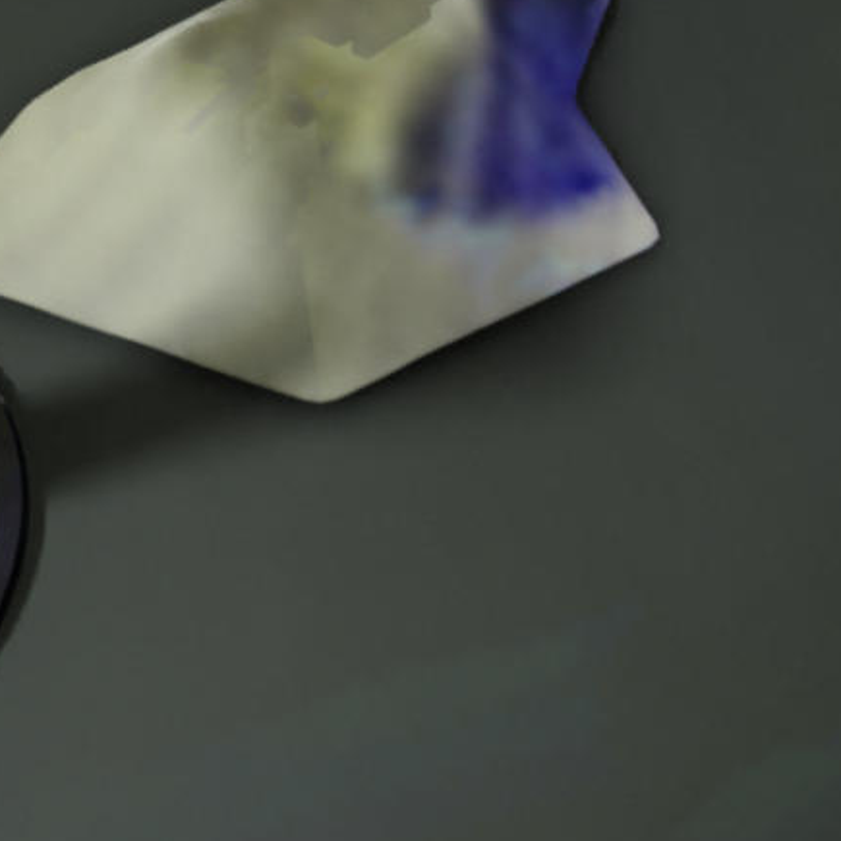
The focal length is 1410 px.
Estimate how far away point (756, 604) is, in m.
0.32
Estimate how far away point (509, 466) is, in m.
0.33
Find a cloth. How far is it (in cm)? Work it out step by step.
Position in the image: (335, 138)
Endpoints: (209, 7), (388, 375)
Apparent span = sqrt((388 - 209)**2 + (375 - 7)**2) = 409 px
True span ~ 10.0 cm
Depth = focal length * true span / apparent span = 1410 * 10.0 / 409 = 34.5 cm
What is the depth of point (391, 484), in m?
0.33
